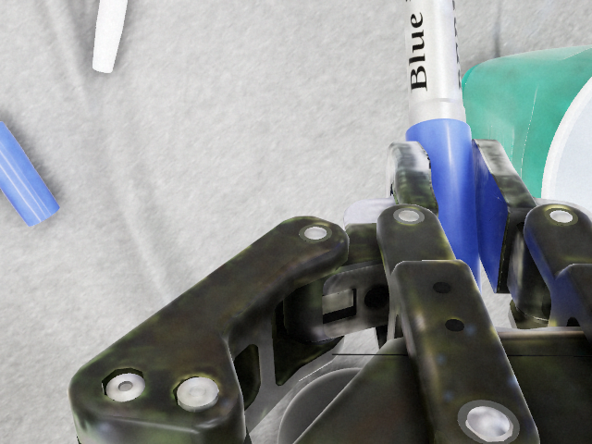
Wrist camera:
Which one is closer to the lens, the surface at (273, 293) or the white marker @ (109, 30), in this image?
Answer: the surface at (273, 293)
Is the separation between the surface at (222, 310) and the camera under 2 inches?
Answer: no
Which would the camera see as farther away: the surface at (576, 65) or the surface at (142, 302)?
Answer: the surface at (142, 302)
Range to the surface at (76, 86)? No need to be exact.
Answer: 11 inches
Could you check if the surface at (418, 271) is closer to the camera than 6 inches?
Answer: yes
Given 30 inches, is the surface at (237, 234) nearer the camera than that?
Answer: yes
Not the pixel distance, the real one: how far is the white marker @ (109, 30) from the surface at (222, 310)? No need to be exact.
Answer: 8 inches
